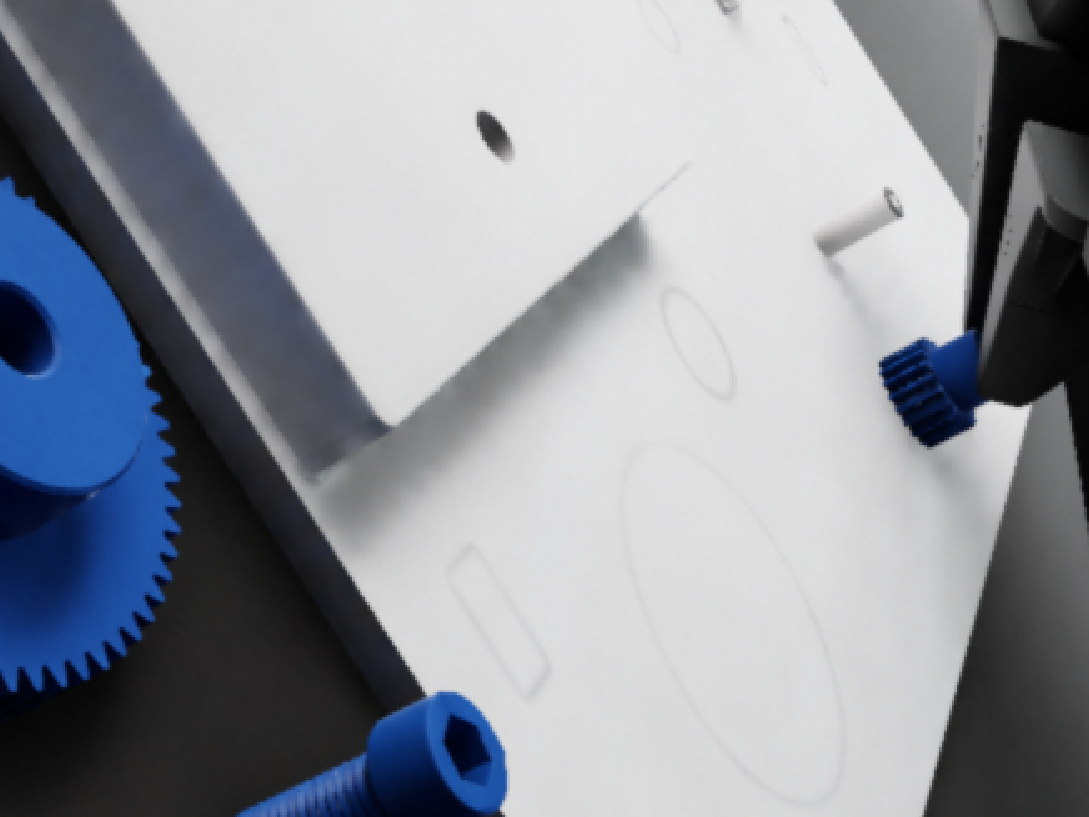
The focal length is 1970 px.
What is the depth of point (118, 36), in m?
0.226
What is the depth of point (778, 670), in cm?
31.4
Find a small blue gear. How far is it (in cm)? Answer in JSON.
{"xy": [917, 391], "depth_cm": 42.6}
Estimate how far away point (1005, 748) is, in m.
0.399
